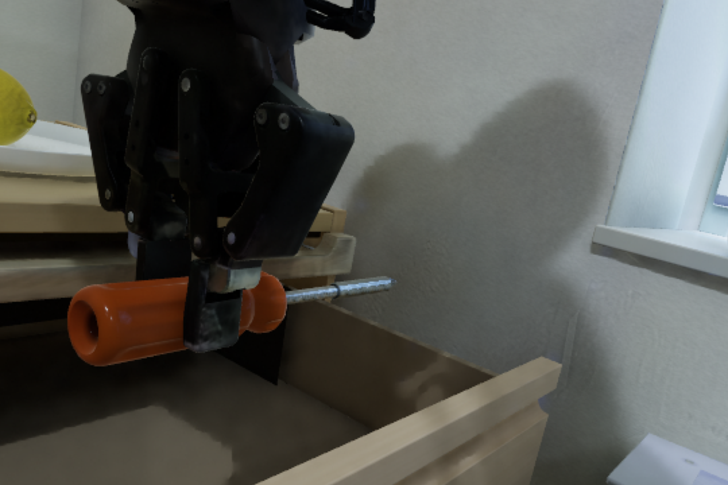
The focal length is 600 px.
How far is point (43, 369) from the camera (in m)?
0.52
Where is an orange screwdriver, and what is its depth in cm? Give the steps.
Position in the image: (100, 322)
Edge pixels: (126, 281), (132, 359)
Apparent size = √((132 − 126)² + (359 − 281)²) = 78 px
Physical size ≈ 3.0 cm
Distance = focal length × physical size / apparent size = 600 × 3.0 / 78 = 23.1 cm
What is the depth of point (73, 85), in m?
1.02
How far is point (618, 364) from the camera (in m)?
0.54
